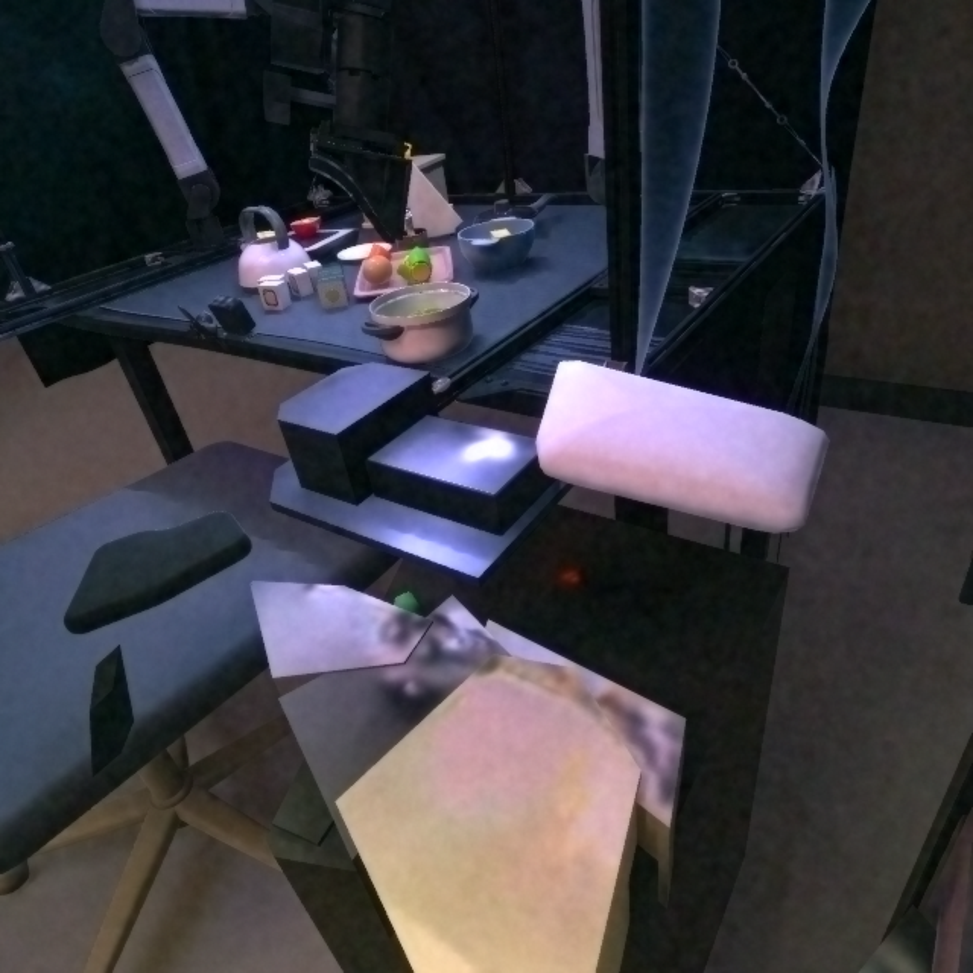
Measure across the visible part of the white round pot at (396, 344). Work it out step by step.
Actual span ≈ 12.4 cm
Edge pixels: (361, 323), (472, 323)
Apparent span = 472 - 361 = 111 px
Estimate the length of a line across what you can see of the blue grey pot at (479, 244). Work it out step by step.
Actual span ≈ 10.9 cm
Edge pixels: (463, 253), (533, 236)
Apparent span = √((533 - 463)² + (253 - 236)²) = 72 px
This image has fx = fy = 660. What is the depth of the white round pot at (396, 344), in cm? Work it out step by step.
Distance = focal length × actual span / apparent span = 660 × 12.4 / 111 = 73.7 cm
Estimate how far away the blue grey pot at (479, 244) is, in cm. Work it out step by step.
Distance = focal length × actual span / apparent span = 660 × 10.9 / 72 = 99.9 cm
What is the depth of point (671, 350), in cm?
64.2
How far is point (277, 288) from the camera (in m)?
0.973
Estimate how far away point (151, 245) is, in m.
1.455
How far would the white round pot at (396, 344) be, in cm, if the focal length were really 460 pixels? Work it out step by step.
Distance = focal length × actual span / apparent span = 460 × 12.4 / 111 = 51.4 cm
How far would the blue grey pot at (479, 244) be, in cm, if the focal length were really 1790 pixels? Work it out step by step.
Distance = focal length × actual span / apparent span = 1790 × 10.9 / 72 = 271.0 cm
